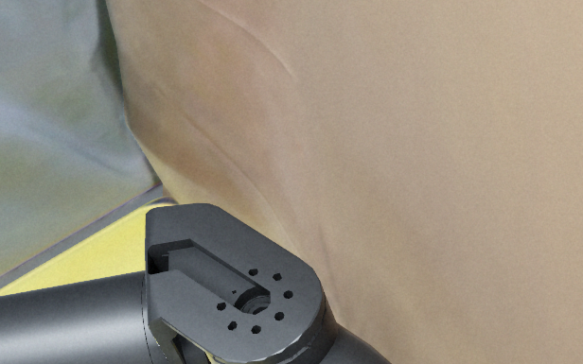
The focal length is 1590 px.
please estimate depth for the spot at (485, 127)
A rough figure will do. 31 inches
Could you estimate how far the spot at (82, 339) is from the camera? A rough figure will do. 38 inches
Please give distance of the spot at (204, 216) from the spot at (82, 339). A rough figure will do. 4 inches
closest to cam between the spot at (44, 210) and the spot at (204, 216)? The spot at (204, 216)
